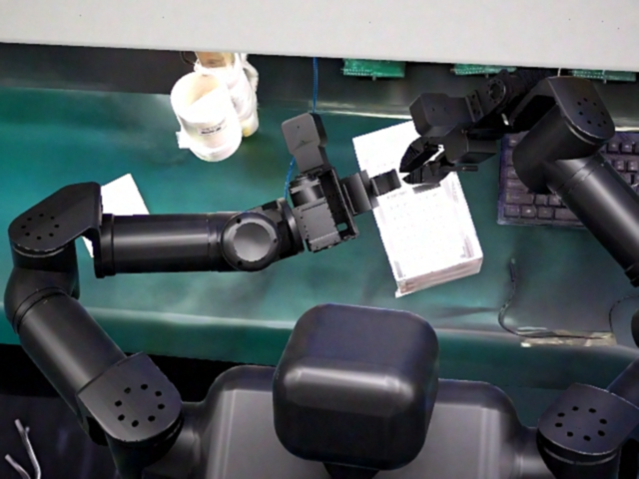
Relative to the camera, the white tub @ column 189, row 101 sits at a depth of 1.80m.
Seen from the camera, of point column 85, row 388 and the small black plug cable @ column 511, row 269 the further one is the small black plug cable @ column 511, row 269.
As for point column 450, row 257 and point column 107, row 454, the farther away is point column 107, row 454.
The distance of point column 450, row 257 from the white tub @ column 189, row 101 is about 0.43m.
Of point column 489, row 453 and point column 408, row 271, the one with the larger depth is point column 408, row 271.
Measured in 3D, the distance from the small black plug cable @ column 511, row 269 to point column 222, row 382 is 0.63m.
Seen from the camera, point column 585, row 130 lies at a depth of 1.55m.
